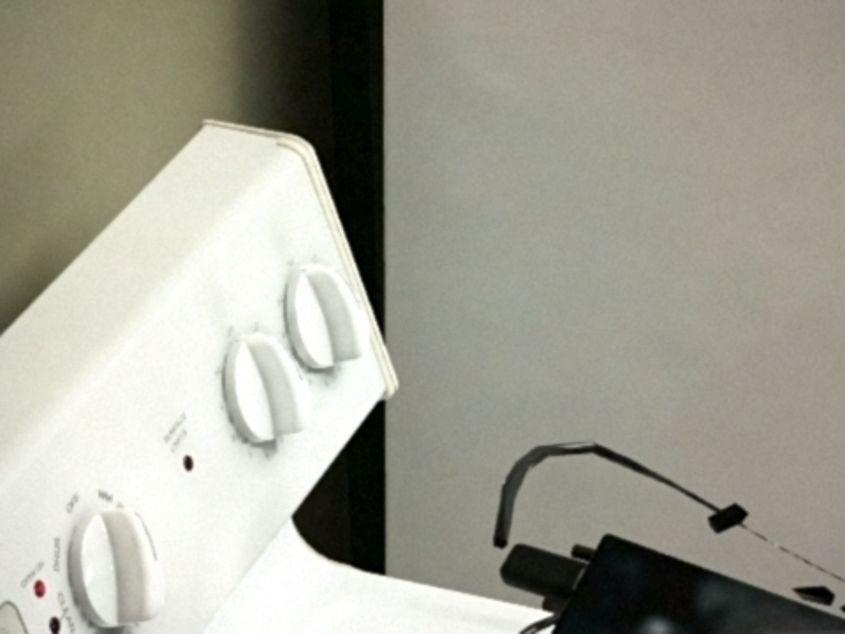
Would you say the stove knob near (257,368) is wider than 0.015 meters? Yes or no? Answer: Yes.
